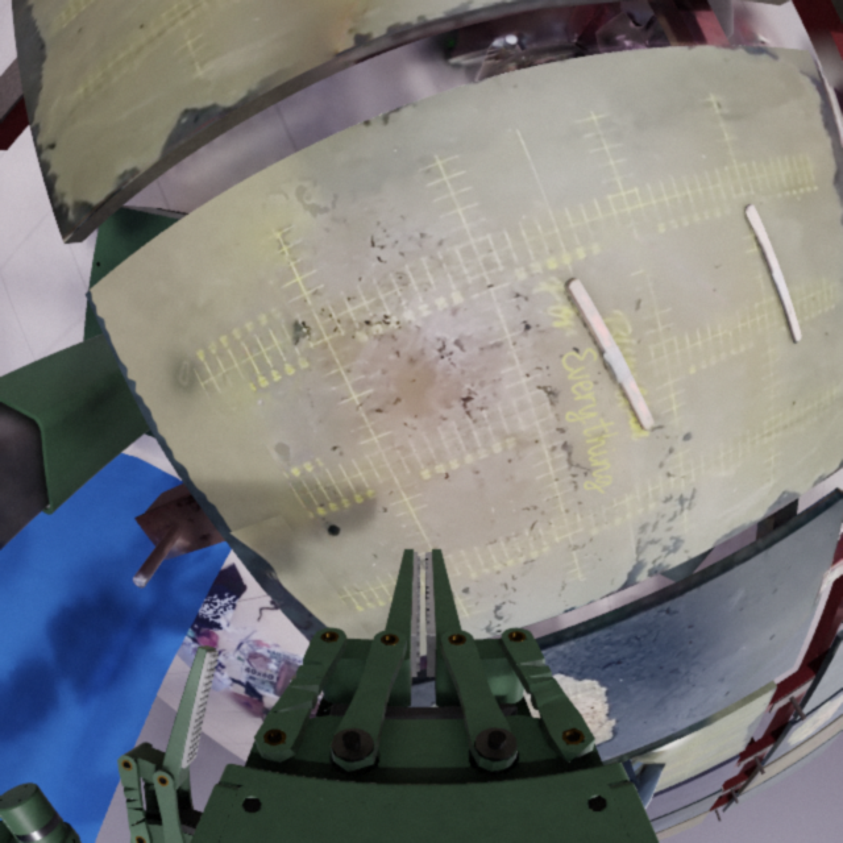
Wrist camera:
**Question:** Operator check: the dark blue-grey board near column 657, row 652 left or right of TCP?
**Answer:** right

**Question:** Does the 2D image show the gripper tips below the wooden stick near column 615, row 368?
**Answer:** yes

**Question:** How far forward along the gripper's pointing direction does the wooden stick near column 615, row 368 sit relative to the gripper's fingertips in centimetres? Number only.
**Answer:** 7.9

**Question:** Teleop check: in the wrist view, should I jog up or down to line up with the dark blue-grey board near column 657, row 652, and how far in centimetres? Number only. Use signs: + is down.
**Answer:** 22.3

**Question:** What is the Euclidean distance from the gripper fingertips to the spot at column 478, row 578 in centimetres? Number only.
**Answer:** 15.0

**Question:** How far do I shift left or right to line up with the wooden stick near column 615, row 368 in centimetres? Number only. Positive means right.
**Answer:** 12.8

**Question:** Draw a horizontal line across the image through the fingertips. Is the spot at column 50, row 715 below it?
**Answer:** yes

